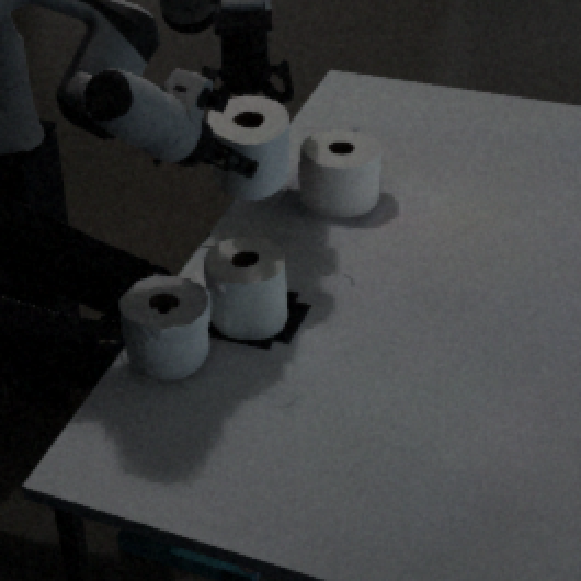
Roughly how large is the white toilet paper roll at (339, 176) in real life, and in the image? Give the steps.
Actual size ≈ 15.7 cm
Opposite edges: (339, 129), (339, 216)
Size in the image = 216 − 129 = 87 px
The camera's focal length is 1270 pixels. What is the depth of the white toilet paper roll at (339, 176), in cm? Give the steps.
Depth = focal length × actual size / size in the image = 1270 × 15.7 / 87 = 229.2 cm
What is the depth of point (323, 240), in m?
2.145
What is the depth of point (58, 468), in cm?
176.9
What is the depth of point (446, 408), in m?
1.800
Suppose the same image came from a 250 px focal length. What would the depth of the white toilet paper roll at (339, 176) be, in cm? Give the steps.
Depth = focal length × actual size / size in the image = 250 × 15.7 / 87 = 45.1 cm
